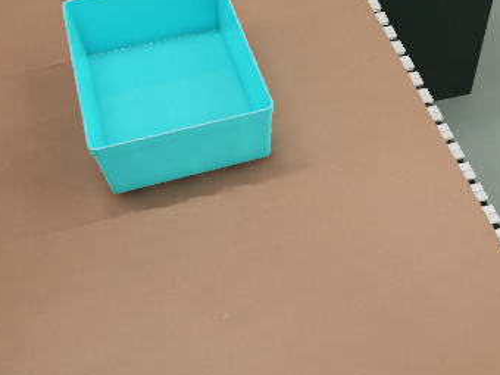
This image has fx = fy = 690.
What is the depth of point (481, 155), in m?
1.985
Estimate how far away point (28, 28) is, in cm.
116.3
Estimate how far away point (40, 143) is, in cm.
100.4
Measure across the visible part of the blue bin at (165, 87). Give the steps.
Real size ~ 24.9 cm
Opposite edges: (79, 99), (257, 64)
Size in pixels = sqrt((257 - 79)**2 + (99 - 64)**2) = 181 px
